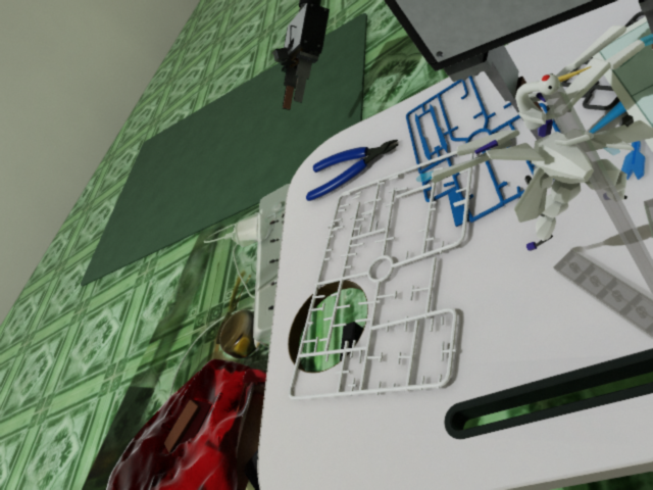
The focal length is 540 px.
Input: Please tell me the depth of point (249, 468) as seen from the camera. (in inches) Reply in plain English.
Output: Depth: 29.6 inches.
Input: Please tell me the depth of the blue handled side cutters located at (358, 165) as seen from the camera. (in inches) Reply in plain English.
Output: Depth: 21.8 inches.
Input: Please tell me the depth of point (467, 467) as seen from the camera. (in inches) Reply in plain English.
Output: Depth: 12.6 inches.
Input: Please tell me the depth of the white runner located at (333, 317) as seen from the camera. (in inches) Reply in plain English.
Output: Depth: 18.2 inches.
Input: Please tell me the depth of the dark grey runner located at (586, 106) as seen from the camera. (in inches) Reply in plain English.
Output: Depth: 16.1 inches.
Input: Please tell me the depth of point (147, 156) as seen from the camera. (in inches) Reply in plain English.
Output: Depth: 80.3 inches.
